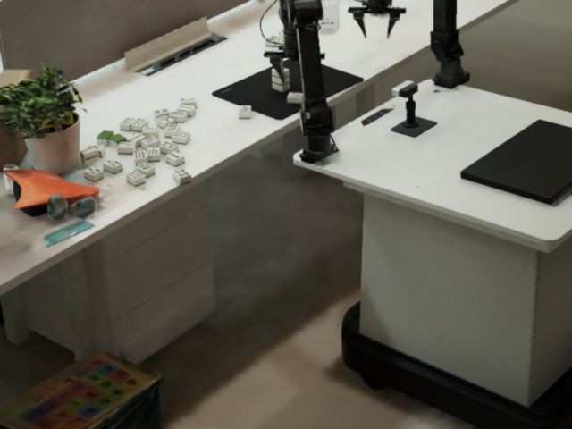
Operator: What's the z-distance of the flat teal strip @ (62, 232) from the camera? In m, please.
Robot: Around 3.03 m.
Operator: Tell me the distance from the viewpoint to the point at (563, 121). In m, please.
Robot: The camera is 3.42 m from the point at (563, 121).
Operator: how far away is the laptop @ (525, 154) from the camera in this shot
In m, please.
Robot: Roughly 3.21 m.
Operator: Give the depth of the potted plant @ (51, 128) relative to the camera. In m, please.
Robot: About 3.27 m from the camera.
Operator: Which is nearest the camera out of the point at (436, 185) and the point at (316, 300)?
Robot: The point at (436, 185) is in front.
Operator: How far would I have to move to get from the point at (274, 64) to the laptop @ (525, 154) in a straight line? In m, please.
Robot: My estimate is 0.77 m.
